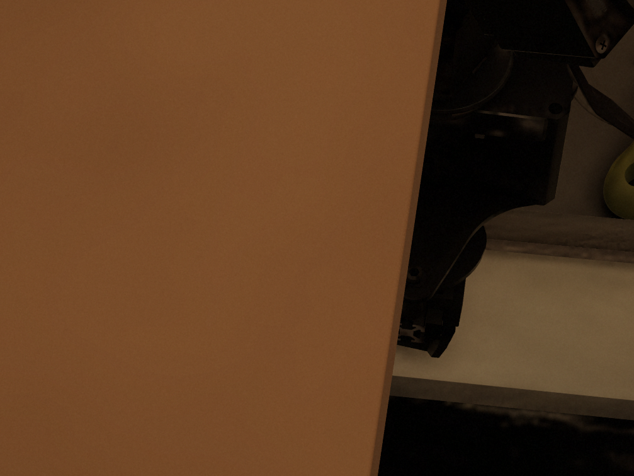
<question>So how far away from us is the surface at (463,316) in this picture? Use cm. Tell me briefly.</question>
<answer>Looks like 77.6 centimetres.</answer>
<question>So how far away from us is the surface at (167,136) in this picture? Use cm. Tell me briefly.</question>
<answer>Looks like 29.8 centimetres.</answer>
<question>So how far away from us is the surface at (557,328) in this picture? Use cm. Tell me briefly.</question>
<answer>Looks like 77.2 centimetres.</answer>
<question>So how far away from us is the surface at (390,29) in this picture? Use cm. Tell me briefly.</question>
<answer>Looks like 30.4 centimetres.</answer>
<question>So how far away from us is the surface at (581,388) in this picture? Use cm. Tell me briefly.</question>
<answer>Looks like 76.1 centimetres.</answer>
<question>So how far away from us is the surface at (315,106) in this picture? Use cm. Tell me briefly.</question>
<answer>Looks like 29.9 centimetres.</answer>
